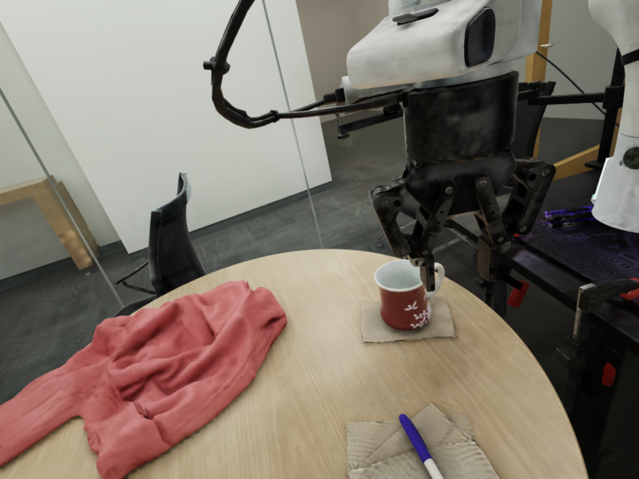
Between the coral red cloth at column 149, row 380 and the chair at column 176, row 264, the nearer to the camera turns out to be the coral red cloth.
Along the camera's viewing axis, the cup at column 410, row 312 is 0.570 m out.
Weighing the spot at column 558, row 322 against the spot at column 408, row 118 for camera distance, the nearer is the spot at column 408, row 118.
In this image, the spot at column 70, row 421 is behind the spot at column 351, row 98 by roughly 0.291 m.
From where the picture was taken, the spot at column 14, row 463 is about 0.528 m away.
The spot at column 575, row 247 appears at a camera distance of 0.584 m.
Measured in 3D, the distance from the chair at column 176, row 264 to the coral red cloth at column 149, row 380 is 0.529 m.
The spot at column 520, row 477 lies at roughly 0.375 m from the camera.
